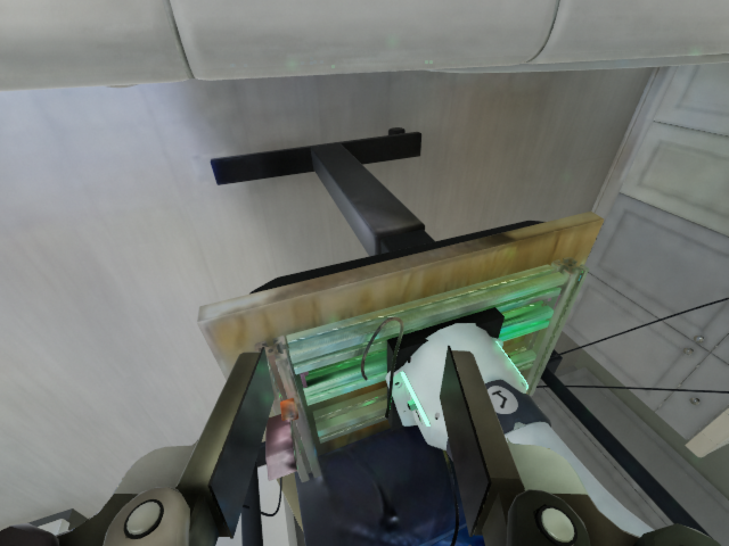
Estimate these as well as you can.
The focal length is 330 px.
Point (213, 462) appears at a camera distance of 0.06 metres.
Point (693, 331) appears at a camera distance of 1.35 metres.
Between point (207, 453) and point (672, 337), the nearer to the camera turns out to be point (207, 453).
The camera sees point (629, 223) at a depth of 1.50 metres.
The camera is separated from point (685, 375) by 1.42 metres.
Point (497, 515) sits 0.06 metres from the camera.
